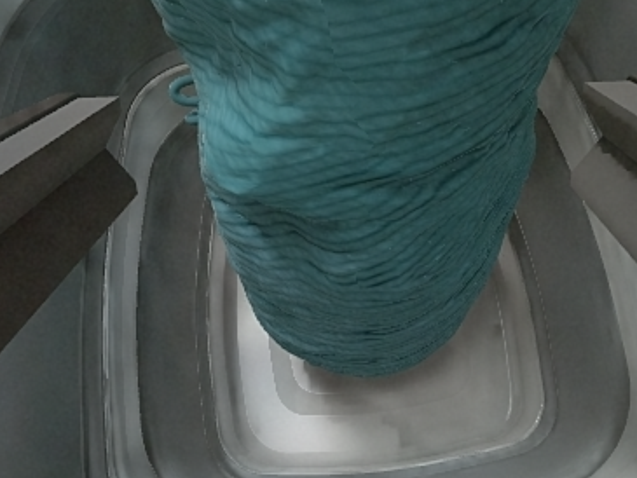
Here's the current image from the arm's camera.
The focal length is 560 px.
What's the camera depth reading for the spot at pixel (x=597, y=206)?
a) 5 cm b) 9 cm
b) 9 cm
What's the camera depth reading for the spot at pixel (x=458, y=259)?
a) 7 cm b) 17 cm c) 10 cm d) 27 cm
b) 17 cm
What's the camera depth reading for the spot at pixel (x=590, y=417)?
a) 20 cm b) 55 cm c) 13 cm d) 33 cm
a) 20 cm
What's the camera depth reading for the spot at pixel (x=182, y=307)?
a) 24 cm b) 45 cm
a) 24 cm
